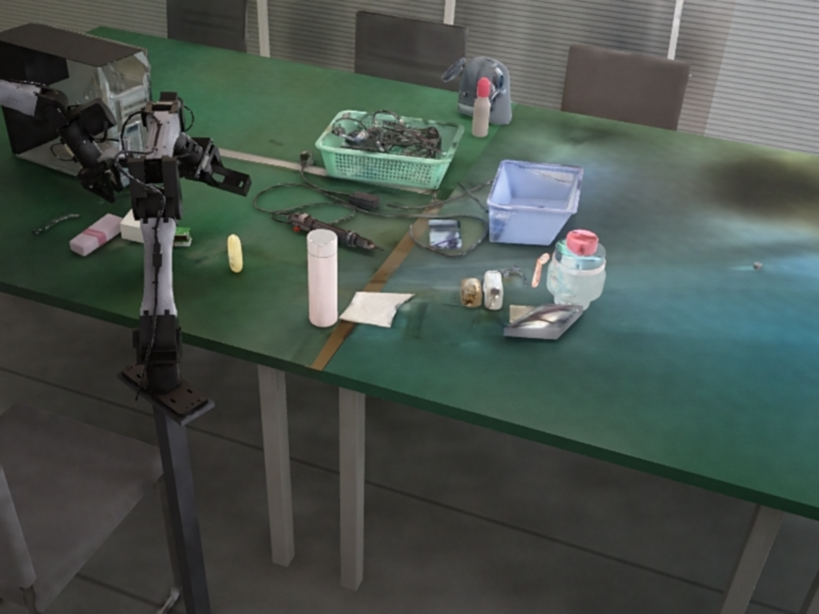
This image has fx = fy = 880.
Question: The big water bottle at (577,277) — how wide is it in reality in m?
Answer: 0.13

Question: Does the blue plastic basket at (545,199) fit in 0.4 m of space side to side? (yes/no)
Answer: yes

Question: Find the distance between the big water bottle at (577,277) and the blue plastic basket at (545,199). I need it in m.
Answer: 0.58

